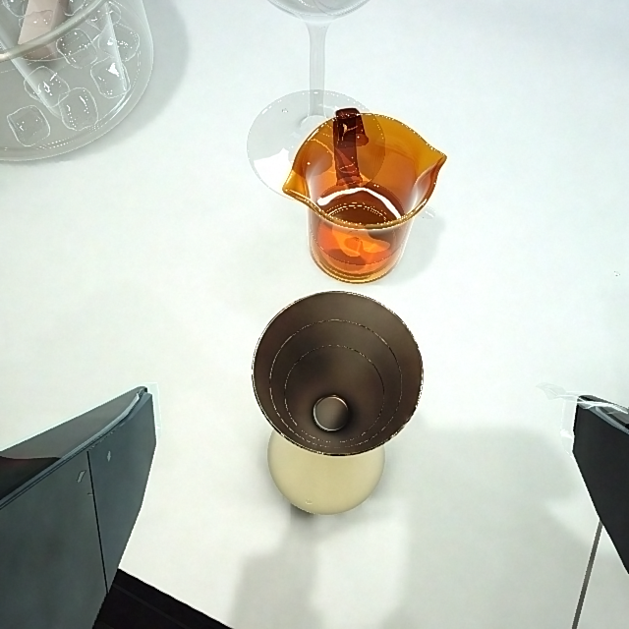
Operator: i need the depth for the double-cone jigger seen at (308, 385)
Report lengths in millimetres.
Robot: ~189 mm
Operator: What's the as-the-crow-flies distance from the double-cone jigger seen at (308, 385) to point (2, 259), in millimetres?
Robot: ~201 mm
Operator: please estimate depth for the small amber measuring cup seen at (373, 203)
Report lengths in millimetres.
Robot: ~297 mm
